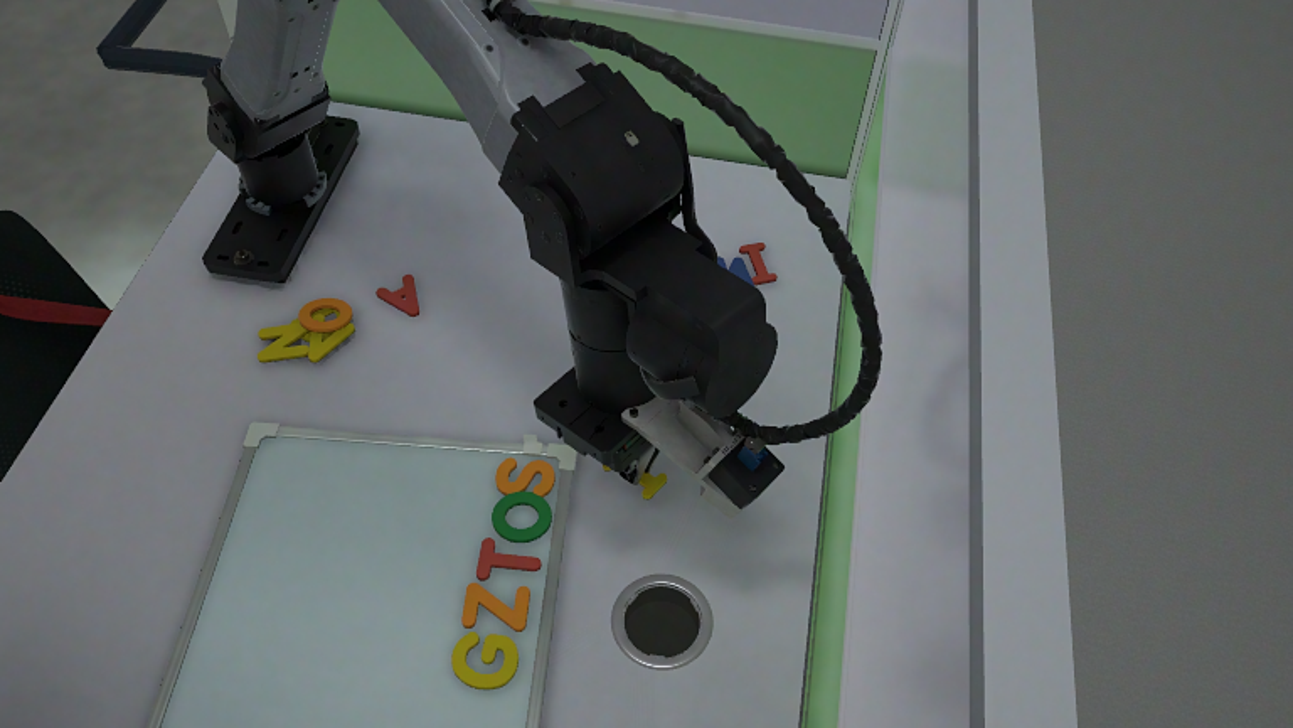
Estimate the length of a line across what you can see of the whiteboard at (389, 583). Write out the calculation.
Physical size: about 24.4 cm
Opposite edges: (200, 574), (556, 591)
Apparent size = sqrt((556 - 200)^2 + (591 - 574)^2) = 356 px
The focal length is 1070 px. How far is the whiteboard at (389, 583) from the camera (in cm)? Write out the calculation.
Distance = focal length * physical size / apparent size = 1070 * 24.4 / 356 = 73.3 cm
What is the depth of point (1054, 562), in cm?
31.7
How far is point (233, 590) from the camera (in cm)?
72.6
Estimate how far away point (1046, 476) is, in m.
0.335
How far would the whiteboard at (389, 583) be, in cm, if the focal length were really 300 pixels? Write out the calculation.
Distance = focal length * physical size / apparent size = 300 * 24.4 / 356 = 20.6 cm
